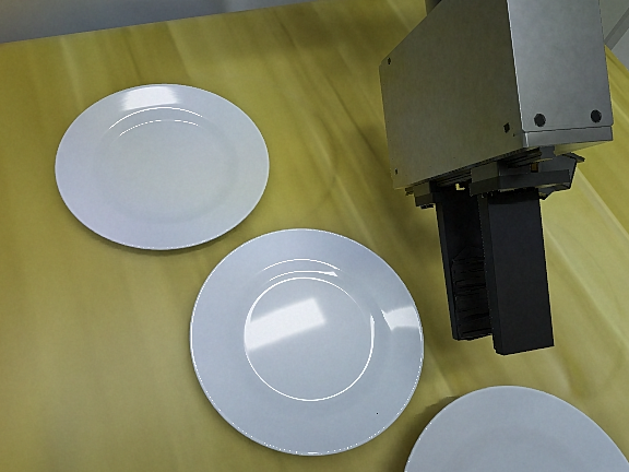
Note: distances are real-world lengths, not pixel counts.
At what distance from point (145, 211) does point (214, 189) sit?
0.049 metres

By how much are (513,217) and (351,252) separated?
0.127 metres

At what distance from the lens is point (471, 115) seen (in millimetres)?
247

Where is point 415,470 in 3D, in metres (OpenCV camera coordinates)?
(0.053, 0.122, 0.277)

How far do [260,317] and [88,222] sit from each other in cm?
12.5

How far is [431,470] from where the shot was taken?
0.281 metres

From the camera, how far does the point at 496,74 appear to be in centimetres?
22.4

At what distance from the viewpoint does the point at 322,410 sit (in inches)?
12.23

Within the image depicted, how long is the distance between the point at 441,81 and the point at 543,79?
0.210 ft

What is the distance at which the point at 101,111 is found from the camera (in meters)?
0.388

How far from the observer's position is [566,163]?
28.5 cm

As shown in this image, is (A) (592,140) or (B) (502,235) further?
(B) (502,235)

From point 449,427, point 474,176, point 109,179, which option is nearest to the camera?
point 474,176

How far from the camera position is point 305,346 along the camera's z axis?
0.330 metres

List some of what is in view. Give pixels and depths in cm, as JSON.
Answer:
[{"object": "white plate", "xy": [306, 310], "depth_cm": 34.3}]

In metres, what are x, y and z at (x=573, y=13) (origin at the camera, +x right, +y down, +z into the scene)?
(0.107, -0.091, 0.219)

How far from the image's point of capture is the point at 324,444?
296 millimetres

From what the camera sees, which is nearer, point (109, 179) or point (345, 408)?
point (345, 408)
